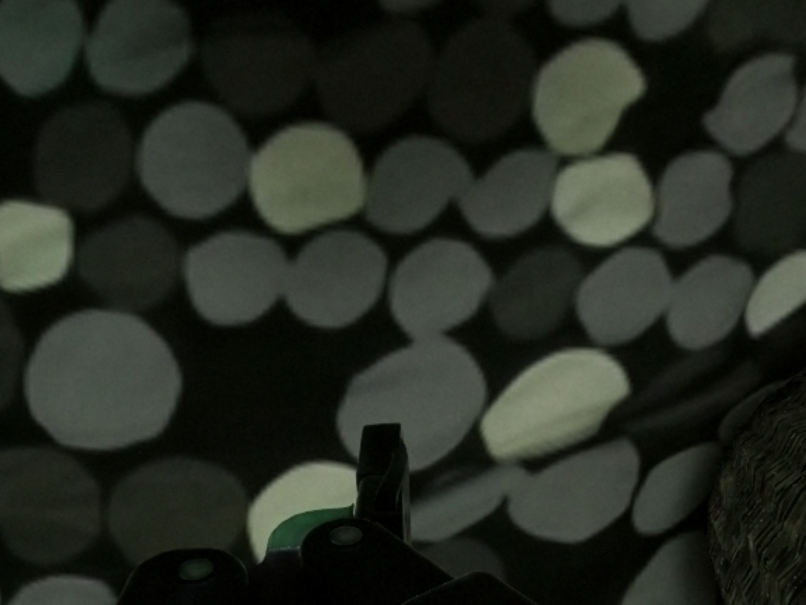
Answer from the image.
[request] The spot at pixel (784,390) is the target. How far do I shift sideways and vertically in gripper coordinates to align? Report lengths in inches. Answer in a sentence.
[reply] The in-plane displacement from the gripper axis to the spot at pixel (784,390) amounts to 7.6 in right and 5.2 in down.
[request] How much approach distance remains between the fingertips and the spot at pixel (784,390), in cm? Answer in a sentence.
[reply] Moving straight along its axis, the tool tip reaches the level of the spot at pixel (784,390) after 37.1 cm.
